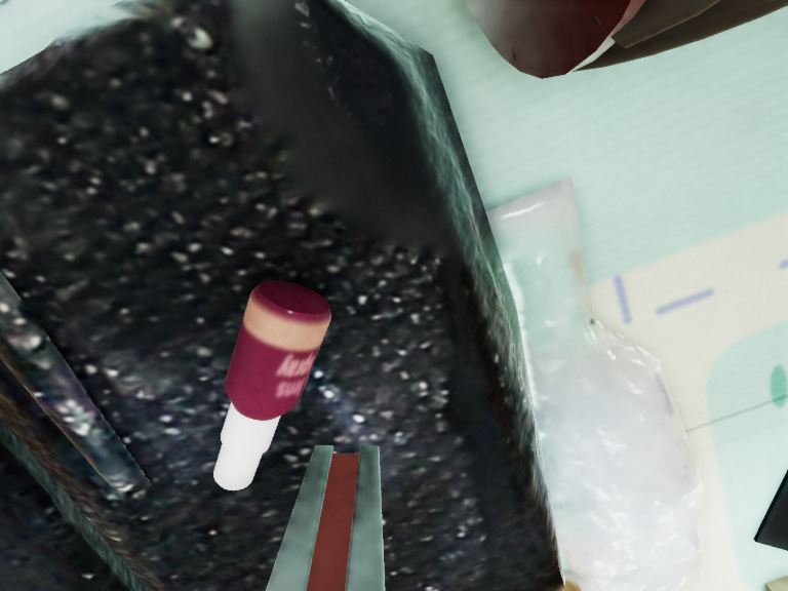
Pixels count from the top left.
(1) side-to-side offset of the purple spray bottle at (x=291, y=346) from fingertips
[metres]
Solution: 0.027 metres left, roughly.
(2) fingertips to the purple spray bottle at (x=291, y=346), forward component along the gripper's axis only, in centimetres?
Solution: Approximately 7.8 centimetres.
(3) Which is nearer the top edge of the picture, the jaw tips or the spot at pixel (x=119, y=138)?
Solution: The spot at pixel (x=119, y=138) is closer to the top edge than the jaw tips.
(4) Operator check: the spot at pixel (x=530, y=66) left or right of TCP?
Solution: Looks like right.
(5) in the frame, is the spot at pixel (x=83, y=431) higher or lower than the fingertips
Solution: The spot at pixel (x=83, y=431) is higher in the frame.
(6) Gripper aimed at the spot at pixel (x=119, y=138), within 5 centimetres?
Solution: no
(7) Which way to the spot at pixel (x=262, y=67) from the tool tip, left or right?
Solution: That's left.
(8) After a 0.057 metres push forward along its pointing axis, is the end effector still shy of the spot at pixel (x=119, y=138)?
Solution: yes
